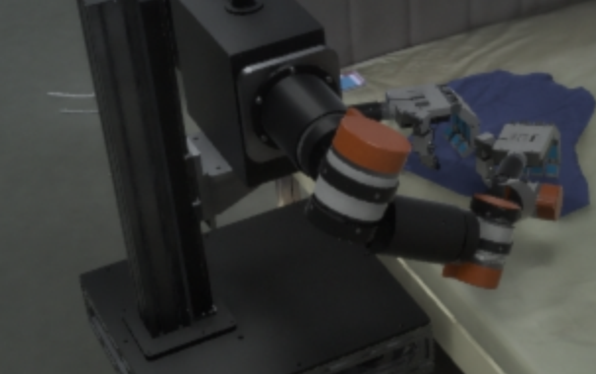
Query: Give me the depth of point column 402, row 300.
Result: About 3.05 metres
Query: which is deeper point column 449, row 71 or point column 595, row 315
Result: Point column 449, row 71
Query: So how far is point column 402, row 300 from point column 144, row 313?
Result: About 0.51 metres
